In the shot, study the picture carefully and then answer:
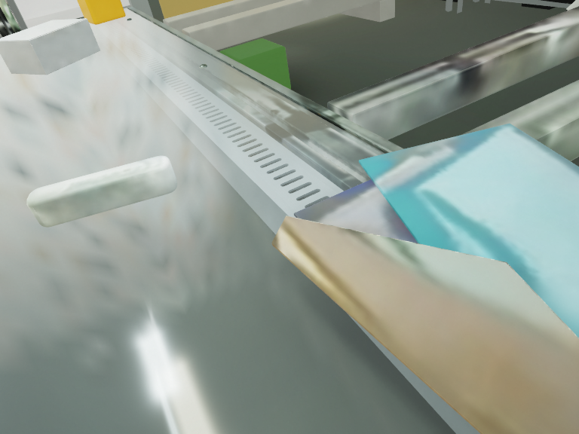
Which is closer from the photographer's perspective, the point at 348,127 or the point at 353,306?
the point at 353,306

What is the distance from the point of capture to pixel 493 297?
141 millimetres

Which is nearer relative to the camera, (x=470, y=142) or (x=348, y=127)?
(x=470, y=142)

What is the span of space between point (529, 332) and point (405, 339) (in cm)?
4.5

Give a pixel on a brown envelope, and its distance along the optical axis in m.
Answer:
(470, 318), 0.146 m

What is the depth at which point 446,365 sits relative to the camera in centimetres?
15.0

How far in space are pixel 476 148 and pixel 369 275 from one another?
140 mm

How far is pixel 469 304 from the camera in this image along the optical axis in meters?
0.15

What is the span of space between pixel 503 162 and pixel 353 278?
0.13 meters

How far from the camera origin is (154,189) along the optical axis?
0.925 ft

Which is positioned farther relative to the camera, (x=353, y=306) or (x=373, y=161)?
(x=373, y=161)

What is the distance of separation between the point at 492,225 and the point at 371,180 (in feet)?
0.25

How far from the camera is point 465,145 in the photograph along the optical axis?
27.1 cm

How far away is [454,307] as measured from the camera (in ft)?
0.49

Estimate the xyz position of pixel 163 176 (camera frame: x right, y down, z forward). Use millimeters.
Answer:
(-85, -27, 279)

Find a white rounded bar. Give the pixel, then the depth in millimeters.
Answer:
[139, 185], 277 millimeters

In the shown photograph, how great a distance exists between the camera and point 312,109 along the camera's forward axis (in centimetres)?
38.0

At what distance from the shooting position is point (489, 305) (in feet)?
0.47

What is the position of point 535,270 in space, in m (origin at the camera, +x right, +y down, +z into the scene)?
(0.109, 0.024, 0.182)
